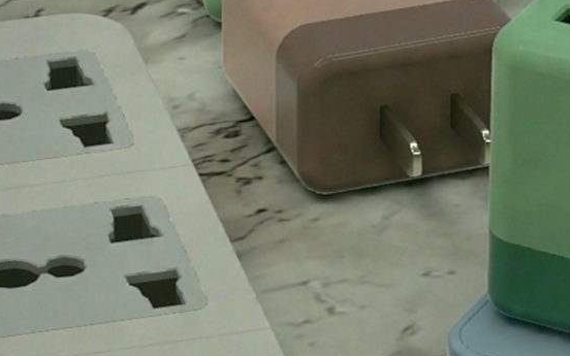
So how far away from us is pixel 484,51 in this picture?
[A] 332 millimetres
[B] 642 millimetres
B
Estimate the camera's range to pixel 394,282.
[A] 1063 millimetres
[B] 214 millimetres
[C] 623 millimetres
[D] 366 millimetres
C
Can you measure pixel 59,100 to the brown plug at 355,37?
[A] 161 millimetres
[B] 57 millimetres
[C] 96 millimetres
B
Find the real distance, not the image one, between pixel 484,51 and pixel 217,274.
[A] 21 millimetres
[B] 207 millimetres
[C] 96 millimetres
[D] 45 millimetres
C
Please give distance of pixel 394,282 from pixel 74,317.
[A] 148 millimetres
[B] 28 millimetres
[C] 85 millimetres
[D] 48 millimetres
C
